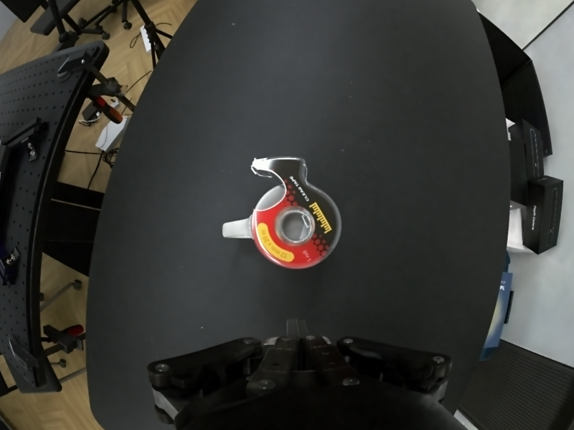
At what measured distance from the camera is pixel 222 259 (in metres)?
0.328

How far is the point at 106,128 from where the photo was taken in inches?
43.48

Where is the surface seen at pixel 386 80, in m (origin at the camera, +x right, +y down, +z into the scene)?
(0.167, -0.224, 0.357)

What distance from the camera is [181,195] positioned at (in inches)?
13.31

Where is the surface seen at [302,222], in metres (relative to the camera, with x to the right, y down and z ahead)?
(0.012, 0.006, 0.205)

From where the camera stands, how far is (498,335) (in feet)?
1.697

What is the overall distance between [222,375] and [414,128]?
0.400 m

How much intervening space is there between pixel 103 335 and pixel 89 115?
4.725ft

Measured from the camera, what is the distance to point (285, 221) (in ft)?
0.672

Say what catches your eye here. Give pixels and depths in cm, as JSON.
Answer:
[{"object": "clear tape dispenser", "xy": [307, 255], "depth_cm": 18.5}, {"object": "black tripod stand", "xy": [154, 38], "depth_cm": 72.9}]

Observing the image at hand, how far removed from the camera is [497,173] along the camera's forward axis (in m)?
0.338

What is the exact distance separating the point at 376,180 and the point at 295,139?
0.424ft

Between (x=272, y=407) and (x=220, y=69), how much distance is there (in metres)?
0.442

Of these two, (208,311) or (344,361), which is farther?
(208,311)

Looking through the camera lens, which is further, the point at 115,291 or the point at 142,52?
the point at 142,52

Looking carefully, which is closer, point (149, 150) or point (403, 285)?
point (403, 285)

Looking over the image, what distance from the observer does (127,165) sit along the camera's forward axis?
1.132 feet

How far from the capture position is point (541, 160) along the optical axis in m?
0.474
